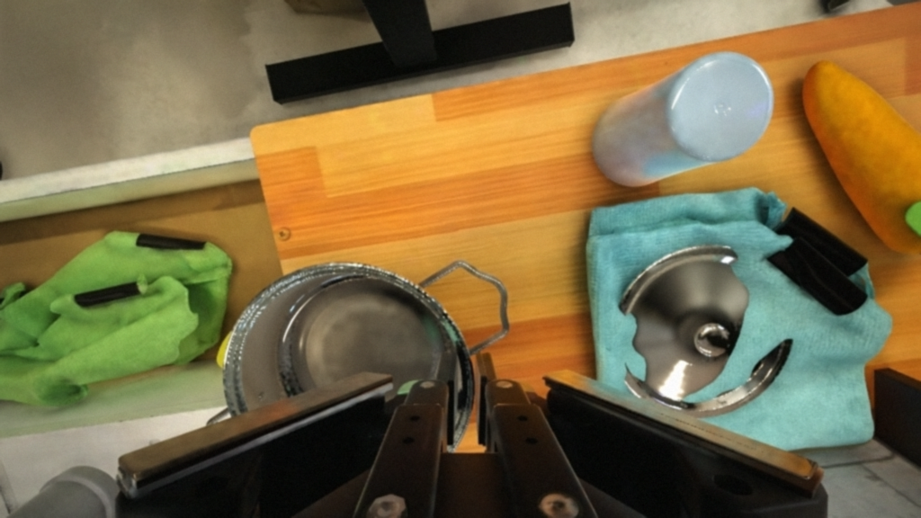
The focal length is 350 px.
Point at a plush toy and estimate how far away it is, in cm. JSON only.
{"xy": [853, 112], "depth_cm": 17.2}
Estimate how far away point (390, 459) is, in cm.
6.5
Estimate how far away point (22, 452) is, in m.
0.231
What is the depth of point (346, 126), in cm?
19.7
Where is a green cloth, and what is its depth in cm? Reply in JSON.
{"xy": [129, 287], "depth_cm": 27.8}
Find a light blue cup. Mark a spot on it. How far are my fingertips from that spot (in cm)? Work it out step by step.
Where the fingertips would meet: pixel (465, 374), depth ≈ 15.4 cm
Light blue cup: pixel (634, 135), depth ≈ 15.5 cm
Forward = object depth − fingertip depth = 15.5 − 15.4 = 0.1 cm
Right of the fingertips ≈ 7.4 cm
Down from the fingertips ≈ -10.4 cm
Total distance = √(forward² + right² + down²) = √(0.1² + 7.4² + (-10.4)²) = 12.8 cm
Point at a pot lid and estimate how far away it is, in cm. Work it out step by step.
Location: (677, 349)
Opposite edges: (625, 382), (749, 301)
Size in pixels = √((749 − 625)² + (382 − 301)²) = 148 px
True size ≈ 8.0 cm
Depth = focal length × true size / size in pixels = 350 × 8.0 / 148 = 18.9 cm
